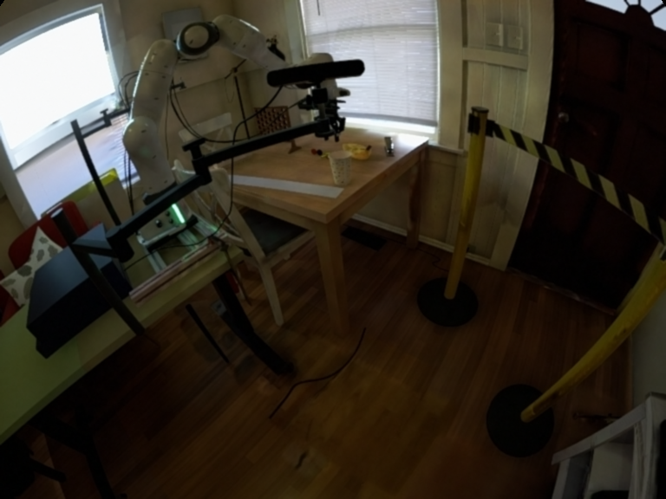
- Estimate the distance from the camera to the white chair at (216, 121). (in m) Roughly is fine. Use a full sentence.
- Along the camera's viewing axis, the white chair at (216, 121) is 1.87 metres out.
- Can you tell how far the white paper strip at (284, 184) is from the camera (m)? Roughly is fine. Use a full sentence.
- By my estimate, the white paper strip at (284, 184) is 1.09 metres from the camera.
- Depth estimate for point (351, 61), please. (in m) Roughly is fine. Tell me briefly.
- The range from the camera to point (351, 61) is 0.42 metres.
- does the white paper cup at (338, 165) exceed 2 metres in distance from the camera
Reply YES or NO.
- NO
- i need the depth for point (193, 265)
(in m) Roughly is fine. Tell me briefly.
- The z-distance from the camera to point (193, 265) is 0.75 metres.
